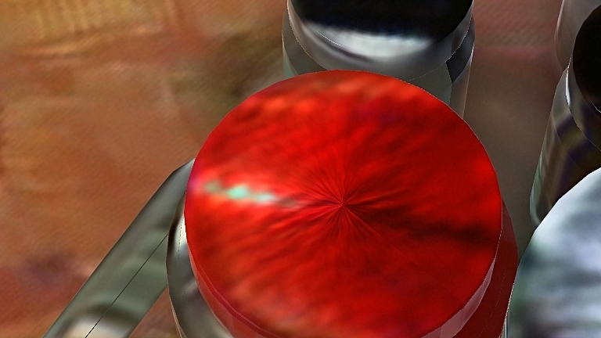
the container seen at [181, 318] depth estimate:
435 millimeters
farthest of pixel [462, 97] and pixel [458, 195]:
Pixel [462, 97]
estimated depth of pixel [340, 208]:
417 millimeters
